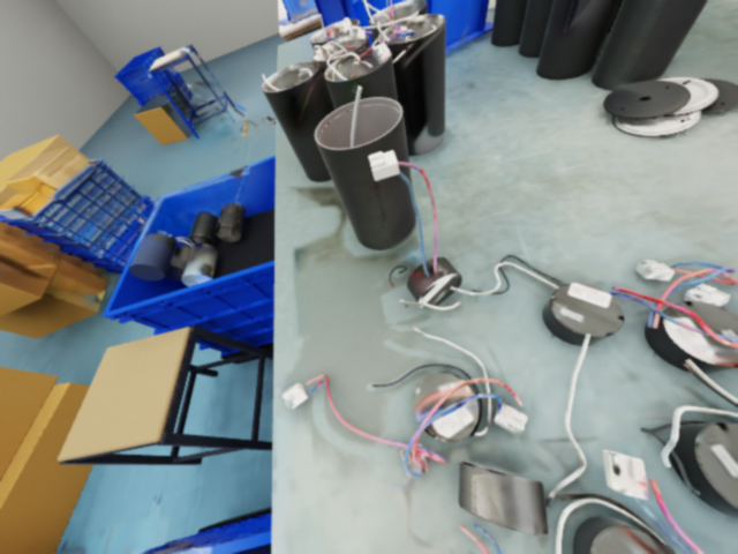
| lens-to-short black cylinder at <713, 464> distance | 6.7 in |
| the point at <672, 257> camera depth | 10.6 in |
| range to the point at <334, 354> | 12.0 in |
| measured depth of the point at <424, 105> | 15.6 in |
